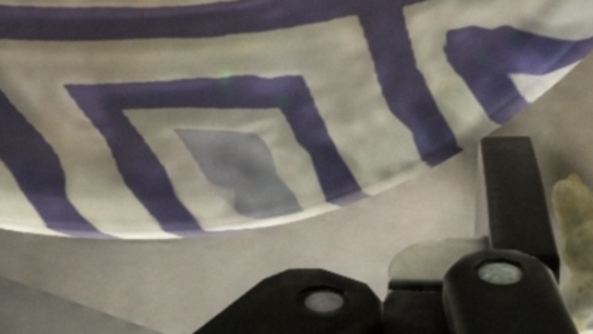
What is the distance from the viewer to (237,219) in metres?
0.14

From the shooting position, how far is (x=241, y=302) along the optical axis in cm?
12.2

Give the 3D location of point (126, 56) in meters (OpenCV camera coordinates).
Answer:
(-0.022, -0.014, 0.158)

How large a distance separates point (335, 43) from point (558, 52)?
0.03 meters

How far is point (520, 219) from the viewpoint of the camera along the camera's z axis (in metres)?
0.14

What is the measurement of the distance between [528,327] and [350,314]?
1.7 cm

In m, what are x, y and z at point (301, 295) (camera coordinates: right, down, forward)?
(0.001, 0.013, 0.124)

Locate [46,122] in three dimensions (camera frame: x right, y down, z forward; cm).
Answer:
(-3.0, -0.5, 14.9)

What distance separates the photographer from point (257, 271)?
18.8 cm

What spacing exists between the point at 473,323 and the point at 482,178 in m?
0.04

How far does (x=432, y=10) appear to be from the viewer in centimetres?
14.4

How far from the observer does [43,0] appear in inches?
6.44

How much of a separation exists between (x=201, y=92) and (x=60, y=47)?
20mm

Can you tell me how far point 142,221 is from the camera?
5.69 inches

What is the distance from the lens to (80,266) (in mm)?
189

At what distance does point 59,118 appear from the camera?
0.492 ft
